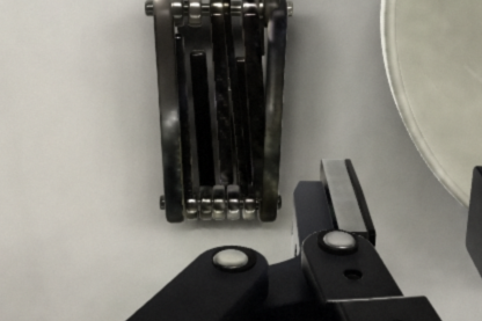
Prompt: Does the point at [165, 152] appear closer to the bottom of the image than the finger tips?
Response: No

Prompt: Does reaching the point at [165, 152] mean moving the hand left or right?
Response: Left

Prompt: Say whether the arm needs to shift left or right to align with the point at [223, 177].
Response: Left

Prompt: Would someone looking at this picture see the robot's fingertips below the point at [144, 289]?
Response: No

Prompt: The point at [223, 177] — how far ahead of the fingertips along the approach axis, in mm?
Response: 98 millimetres

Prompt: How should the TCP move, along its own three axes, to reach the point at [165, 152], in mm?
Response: 66 millimetres left / 26 millimetres down / 96 millimetres forward

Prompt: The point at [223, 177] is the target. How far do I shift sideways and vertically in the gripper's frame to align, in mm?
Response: 45 millimetres left / 37 millimetres down

